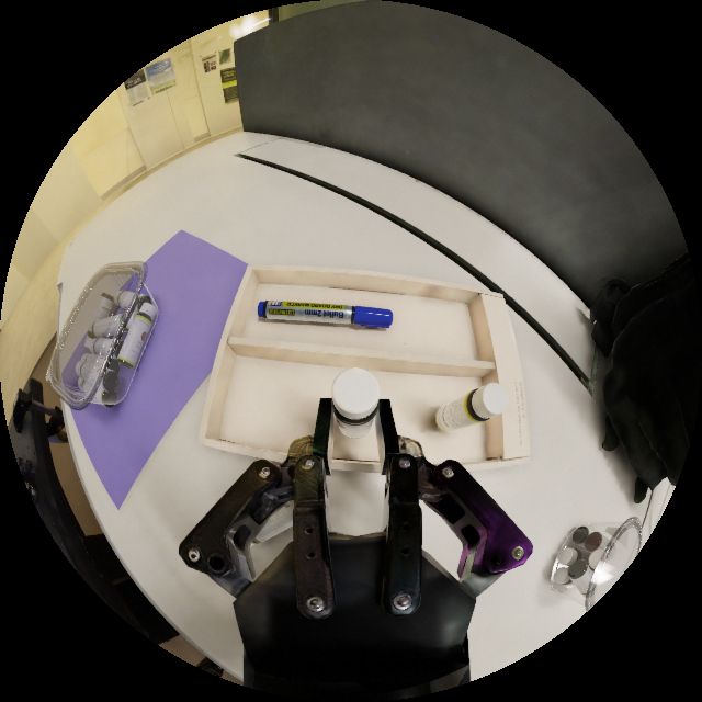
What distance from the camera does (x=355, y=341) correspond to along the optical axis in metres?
0.230

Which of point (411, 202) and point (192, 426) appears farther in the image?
point (411, 202)

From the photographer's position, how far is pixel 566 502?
6.34 inches

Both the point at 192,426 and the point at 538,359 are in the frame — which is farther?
the point at 538,359

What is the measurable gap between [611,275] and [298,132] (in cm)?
79.6

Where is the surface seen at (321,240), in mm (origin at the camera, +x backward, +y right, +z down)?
(-291, -38, -143)

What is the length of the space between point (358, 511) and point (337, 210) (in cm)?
37.9

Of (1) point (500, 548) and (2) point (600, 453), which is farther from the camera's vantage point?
(2) point (600, 453)

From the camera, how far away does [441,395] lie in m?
0.211

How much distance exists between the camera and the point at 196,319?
23.3 cm

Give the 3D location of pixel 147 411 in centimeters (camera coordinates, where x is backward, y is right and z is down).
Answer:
(-18.6, -21.3, 6.4)

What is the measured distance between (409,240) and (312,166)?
304 millimetres

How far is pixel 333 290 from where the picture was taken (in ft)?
0.833

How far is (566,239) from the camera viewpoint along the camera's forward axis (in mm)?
256

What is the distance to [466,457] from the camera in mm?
187

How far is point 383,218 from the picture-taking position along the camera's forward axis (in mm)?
319

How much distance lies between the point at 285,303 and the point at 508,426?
9.21 inches
